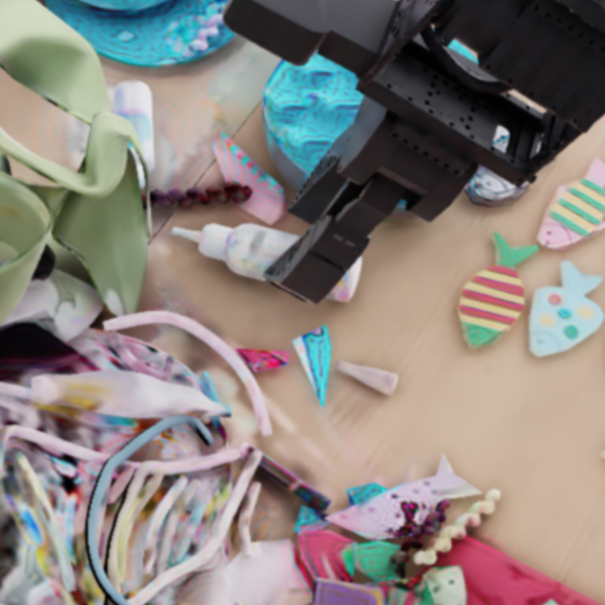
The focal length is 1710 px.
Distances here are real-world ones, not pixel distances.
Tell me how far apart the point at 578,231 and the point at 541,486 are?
0.175m

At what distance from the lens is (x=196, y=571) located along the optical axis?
0.909 meters

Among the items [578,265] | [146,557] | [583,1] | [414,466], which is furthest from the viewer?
[578,265]

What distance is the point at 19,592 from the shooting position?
33.73 inches

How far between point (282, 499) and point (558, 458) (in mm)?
156

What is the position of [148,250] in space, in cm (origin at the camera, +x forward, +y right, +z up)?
(103.5, -9.3, 3.2)

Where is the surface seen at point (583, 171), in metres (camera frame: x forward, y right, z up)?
(1.072, 0.175, 0.082)

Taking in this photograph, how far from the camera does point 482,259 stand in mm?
1034

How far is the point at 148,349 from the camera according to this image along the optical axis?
39.00 inches

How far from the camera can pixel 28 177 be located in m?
1.064

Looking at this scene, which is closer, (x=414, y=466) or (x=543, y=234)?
(x=414, y=466)

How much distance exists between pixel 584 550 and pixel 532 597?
0.044 m

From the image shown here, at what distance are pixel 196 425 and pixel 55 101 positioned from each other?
194mm

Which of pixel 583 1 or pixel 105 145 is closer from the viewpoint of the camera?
pixel 583 1

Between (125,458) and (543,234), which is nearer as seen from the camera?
(125,458)

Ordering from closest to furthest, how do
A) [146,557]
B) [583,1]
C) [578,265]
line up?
[583,1] → [146,557] → [578,265]

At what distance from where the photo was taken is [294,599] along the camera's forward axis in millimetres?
905

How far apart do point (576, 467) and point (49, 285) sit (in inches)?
12.21

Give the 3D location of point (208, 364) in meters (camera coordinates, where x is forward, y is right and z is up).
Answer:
(0.991, -0.055, -0.036)

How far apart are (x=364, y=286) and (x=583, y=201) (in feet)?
0.489

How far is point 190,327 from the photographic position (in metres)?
0.967

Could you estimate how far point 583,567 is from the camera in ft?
3.029

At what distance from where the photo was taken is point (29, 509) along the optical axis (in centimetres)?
89.5
